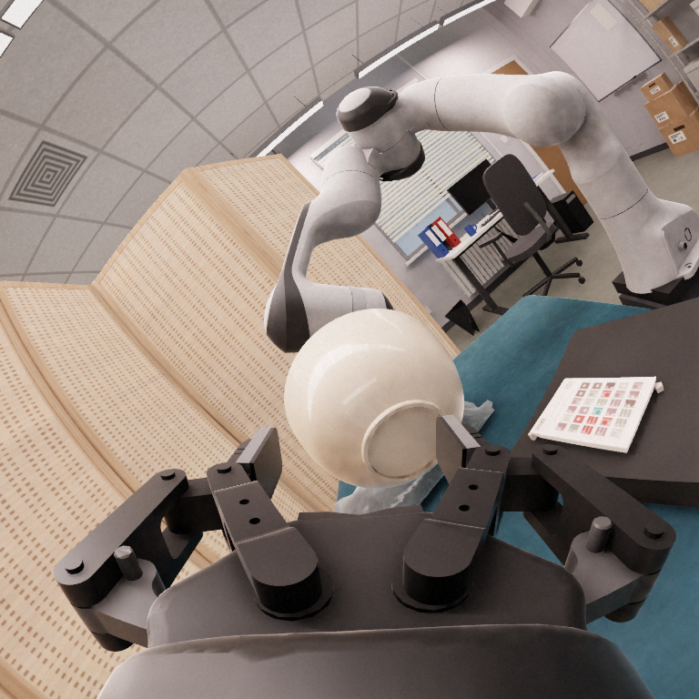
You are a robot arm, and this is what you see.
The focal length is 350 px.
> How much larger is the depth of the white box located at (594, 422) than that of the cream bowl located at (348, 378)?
13.1 centimeters
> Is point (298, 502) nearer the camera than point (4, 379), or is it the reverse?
point (4, 379)
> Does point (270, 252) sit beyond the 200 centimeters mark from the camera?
no
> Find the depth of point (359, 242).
130.7 centimeters
